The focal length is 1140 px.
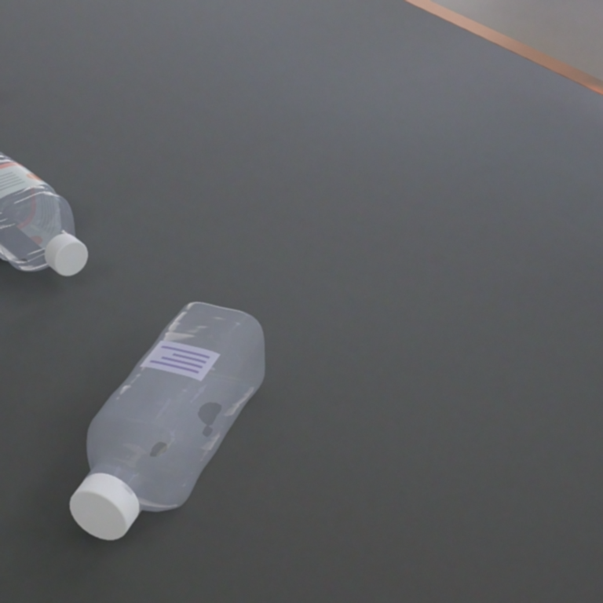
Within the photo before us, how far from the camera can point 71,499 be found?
696mm

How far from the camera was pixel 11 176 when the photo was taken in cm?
99.3

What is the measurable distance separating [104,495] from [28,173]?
16.11 inches

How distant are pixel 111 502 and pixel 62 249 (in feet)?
1.009

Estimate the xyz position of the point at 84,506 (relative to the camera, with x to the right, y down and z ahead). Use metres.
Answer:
(-0.133, 0.125, 0.695)

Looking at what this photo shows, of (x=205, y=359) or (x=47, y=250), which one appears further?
(x=47, y=250)

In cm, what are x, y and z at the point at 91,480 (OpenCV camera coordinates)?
(-12.9, 10.9, 69.6)

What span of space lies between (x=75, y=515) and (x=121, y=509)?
0.118ft

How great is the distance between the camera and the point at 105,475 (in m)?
0.697

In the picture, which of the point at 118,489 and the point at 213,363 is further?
the point at 213,363

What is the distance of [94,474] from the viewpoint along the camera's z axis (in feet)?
2.299

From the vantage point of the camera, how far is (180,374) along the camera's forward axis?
756mm

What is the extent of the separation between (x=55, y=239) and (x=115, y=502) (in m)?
0.321

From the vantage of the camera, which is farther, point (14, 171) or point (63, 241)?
point (14, 171)

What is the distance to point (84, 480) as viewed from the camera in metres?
0.703

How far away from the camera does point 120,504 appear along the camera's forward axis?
0.687 m

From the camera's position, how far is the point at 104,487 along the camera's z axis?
68.9 centimetres
